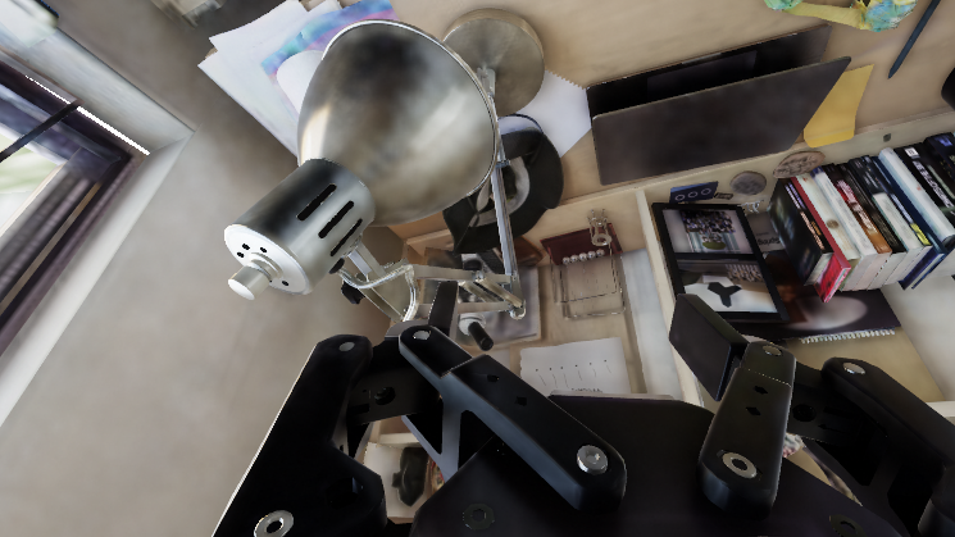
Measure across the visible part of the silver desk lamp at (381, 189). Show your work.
True span ≈ 18.2 cm
Endpoints: (372, 302), (395, 20)
Span in the image = sqrt((395 - 372)^2 + (302 - 20)^2) = 283 px
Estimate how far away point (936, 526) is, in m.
0.07
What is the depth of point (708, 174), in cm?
82.5
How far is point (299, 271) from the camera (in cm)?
20.0
